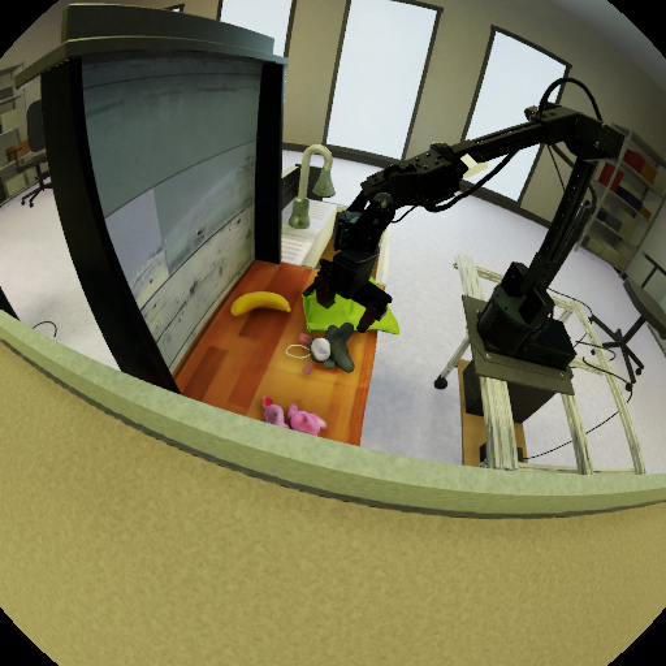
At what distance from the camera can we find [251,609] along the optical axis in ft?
0.318

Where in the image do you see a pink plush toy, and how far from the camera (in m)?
(302, 419), 0.312 m

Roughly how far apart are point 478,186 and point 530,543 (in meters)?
0.322

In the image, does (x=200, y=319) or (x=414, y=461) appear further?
(x=200, y=319)

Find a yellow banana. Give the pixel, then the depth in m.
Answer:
(258, 297), 0.433 m

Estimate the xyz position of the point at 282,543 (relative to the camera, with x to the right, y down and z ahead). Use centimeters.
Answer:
(-2.6, 10.8, 12.5)

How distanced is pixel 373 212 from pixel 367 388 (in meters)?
0.220

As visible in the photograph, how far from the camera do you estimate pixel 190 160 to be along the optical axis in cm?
25.4

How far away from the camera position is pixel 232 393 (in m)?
0.343

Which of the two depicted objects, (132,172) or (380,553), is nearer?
(380,553)

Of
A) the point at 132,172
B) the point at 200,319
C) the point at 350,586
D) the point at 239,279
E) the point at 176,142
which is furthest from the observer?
the point at 239,279

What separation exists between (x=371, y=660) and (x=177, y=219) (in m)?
0.390

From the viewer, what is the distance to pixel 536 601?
0.099 metres

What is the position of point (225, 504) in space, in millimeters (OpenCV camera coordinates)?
(-58, 92, 134)

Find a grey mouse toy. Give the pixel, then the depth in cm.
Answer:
(337, 345), 38.6 cm

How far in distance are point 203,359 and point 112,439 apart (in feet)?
0.759

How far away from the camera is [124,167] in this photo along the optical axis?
16.9 cm

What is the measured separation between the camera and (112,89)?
117mm

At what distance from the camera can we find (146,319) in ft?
0.867

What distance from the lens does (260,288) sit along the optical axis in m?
0.483
